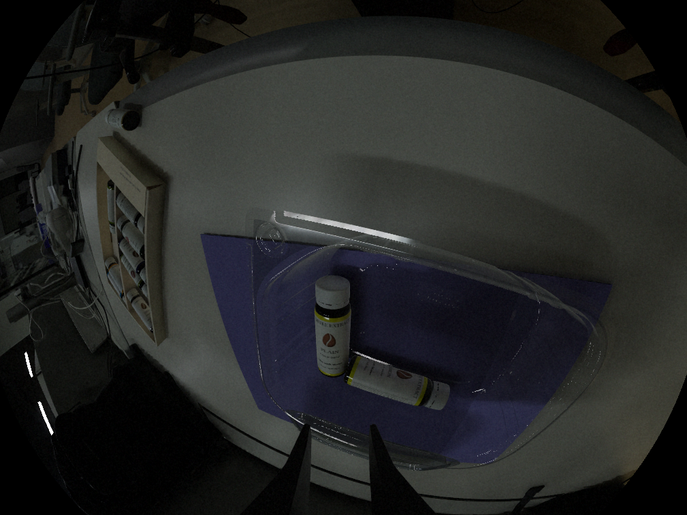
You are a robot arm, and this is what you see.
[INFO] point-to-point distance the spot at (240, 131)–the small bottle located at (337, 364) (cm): 17.9
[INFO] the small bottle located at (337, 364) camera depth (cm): 16.7
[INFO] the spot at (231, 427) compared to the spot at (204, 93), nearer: spot at (204, 93)
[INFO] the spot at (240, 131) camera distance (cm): 15.1
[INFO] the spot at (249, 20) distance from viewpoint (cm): 69.8
